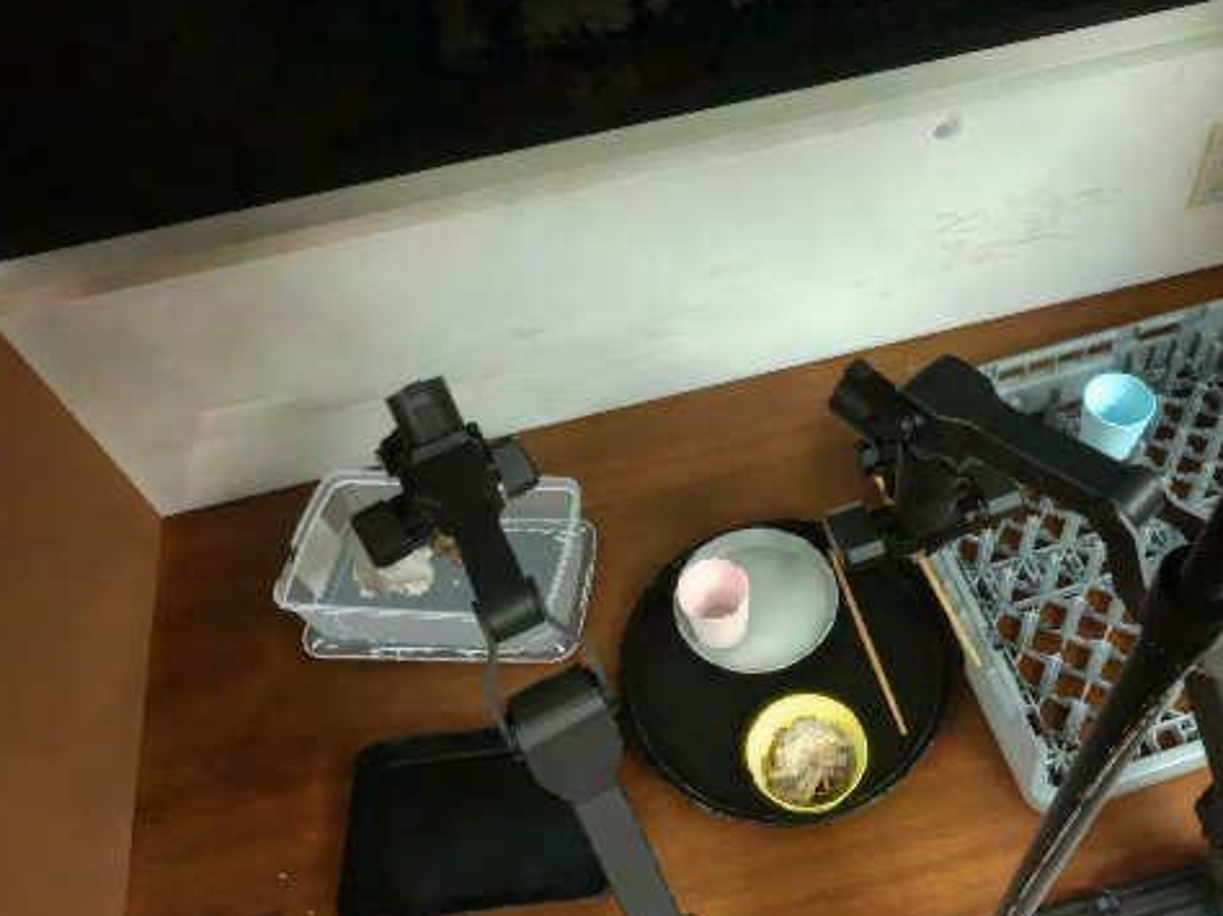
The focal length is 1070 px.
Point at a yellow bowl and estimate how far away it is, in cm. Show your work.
Location: (765, 728)
Edge pixels: (765, 709), (848, 793)
Size in pixels = √((848 - 765)² + (793 - 709)²) = 118 px
Physical size ≈ 11.7 cm
Distance from the camera = focal length · physical size / size in pixels = 1070 · 11.7 / 118 = 106.1 cm
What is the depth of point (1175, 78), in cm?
123.2
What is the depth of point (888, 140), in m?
1.199
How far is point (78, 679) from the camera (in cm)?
108.9
